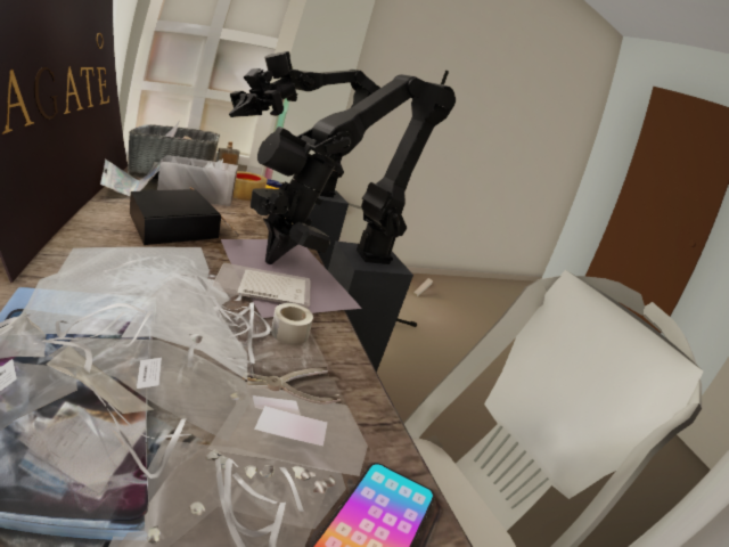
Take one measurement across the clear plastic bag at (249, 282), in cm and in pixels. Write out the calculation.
Real span ≈ 15.2 cm
Opposite edges: (216, 276), (309, 293)
Span in pixels = √((309 − 216)² + (293 − 276)²) = 95 px
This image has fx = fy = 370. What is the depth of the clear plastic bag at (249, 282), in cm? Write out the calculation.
Depth = focal length × real span / span in pixels = 370 × 15.2 / 95 = 59.2 cm
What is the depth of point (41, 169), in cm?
47.2
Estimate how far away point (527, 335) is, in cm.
70.0
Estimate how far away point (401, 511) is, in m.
0.287
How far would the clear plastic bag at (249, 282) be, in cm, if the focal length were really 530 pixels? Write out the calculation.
Depth = focal length × real span / span in pixels = 530 × 15.2 / 95 = 84.8 cm
